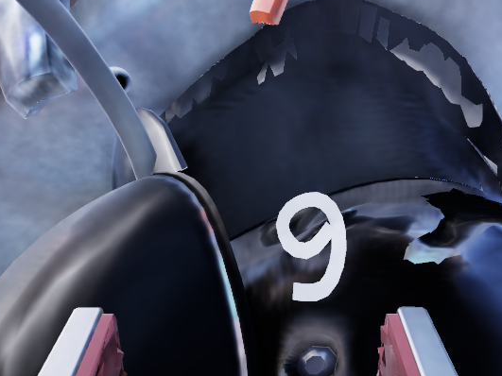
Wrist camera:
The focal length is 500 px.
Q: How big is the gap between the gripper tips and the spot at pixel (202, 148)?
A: 213 millimeters
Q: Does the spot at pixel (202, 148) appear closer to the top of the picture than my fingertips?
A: yes
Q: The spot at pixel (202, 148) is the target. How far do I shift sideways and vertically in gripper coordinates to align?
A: 34 millimeters to the left; 46 millimeters down
